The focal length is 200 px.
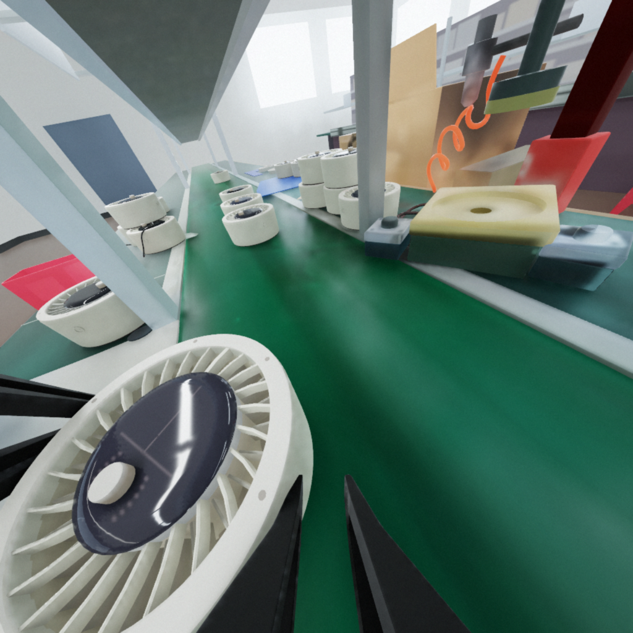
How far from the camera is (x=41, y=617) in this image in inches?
2.80

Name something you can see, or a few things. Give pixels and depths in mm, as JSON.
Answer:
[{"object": "pale yellow block", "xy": [454, 232], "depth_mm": 298}, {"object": "grey upright post", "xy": [105, 254], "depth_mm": 262}]

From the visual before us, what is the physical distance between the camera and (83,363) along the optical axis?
31.0 cm

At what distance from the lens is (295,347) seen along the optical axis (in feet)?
0.88

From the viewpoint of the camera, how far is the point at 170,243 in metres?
0.64

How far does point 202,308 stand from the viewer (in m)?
0.37

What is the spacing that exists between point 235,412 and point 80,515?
0.230 feet

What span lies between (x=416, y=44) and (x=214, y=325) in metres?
0.85

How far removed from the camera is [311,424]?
0.20m

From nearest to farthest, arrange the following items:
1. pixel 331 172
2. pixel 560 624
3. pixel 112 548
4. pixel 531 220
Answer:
pixel 112 548, pixel 560 624, pixel 531 220, pixel 331 172

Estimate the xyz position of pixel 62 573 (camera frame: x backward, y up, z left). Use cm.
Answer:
(-9.0, -11.3, 11.1)

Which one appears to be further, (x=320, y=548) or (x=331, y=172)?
(x=331, y=172)

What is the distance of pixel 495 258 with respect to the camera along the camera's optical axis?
0.28 meters

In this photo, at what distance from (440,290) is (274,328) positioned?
24.9cm

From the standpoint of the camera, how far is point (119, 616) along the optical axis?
69mm

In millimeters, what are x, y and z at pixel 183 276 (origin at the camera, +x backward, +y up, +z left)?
(-489, 95, 317)

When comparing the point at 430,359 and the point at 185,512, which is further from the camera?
the point at 430,359

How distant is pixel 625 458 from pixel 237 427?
26.2 cm
